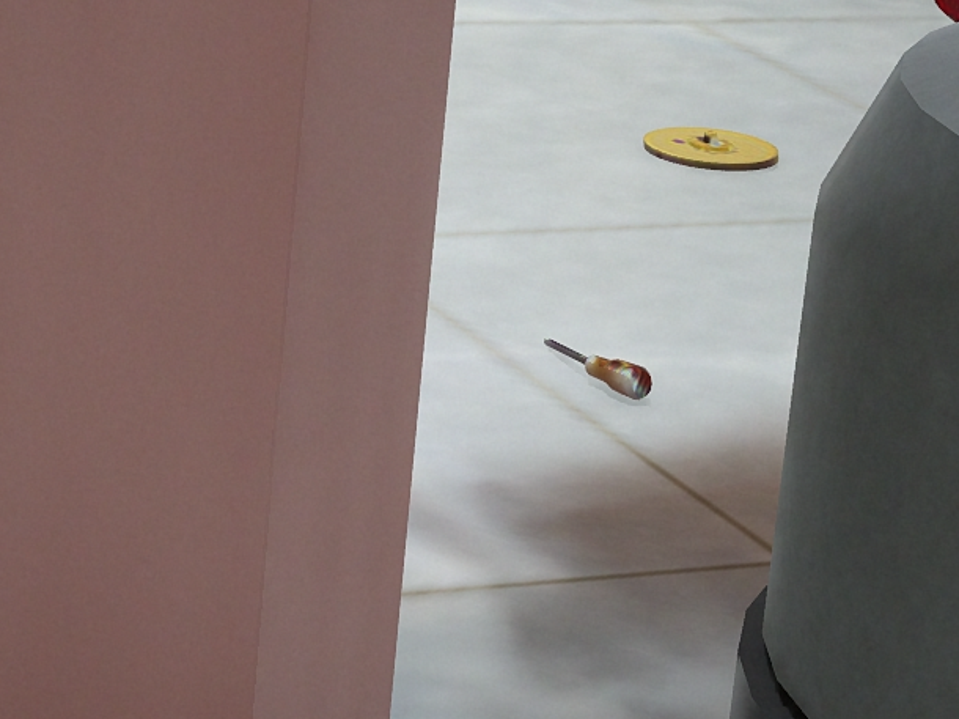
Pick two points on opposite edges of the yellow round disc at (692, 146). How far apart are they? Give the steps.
Physical size: about 6.7 cm
Edge pixels: (643, 142), (777, 155)
Size in pixels = sqrt((777 - 643)^2 + (155 - 142)^2) = 135 px
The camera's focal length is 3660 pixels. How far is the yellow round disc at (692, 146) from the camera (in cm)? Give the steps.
Depth = focal length * physical size / size in pixels = 3660 * 6.7 / 135 = 181.6 cm
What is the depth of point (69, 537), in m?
1.008
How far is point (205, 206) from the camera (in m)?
0.969
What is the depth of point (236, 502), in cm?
98.5
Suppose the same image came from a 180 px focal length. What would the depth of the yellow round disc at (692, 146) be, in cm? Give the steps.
Depth = focal length * physical size / size in pixels = 180 * 6.7 / 135 = 8.9 cm
